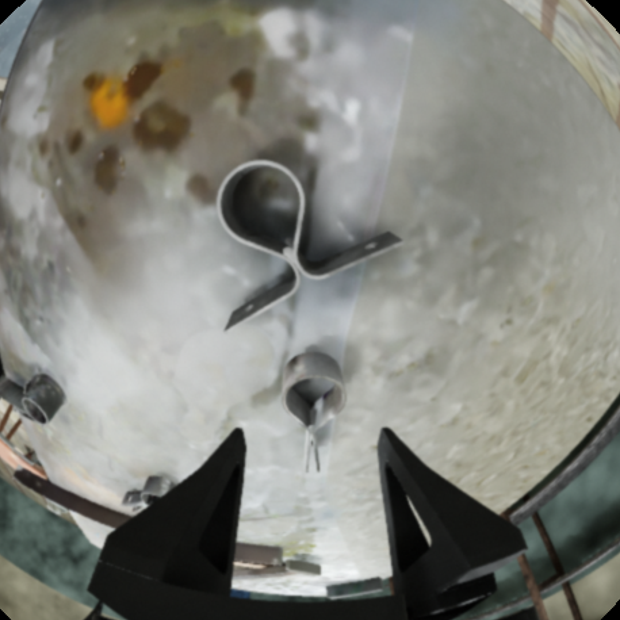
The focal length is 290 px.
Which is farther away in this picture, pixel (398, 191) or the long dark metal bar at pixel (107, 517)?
The long dark metal bar at pixel (107, 517).
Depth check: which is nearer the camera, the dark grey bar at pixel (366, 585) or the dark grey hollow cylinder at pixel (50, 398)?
The dark grey hollow cylinder.
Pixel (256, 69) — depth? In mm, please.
106 mm.
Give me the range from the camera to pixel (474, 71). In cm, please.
10.4 cm.
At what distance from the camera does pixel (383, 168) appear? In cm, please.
13.1 cm.
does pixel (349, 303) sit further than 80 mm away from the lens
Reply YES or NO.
YES.
